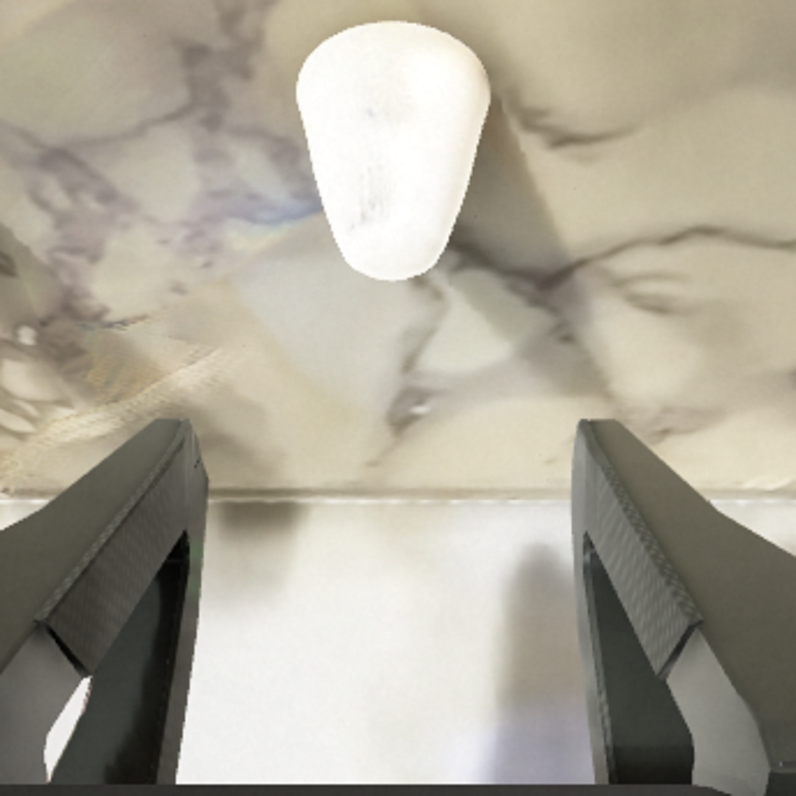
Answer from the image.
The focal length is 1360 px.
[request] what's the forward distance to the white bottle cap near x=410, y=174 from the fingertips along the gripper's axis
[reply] Around 2.3 cm
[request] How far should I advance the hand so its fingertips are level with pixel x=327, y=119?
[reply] Around 3.3 cm
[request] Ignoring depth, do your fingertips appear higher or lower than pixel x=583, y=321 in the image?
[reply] Lower
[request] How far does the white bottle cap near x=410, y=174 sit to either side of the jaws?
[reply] Right by 0.3 cm
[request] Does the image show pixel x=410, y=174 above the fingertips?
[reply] Yes
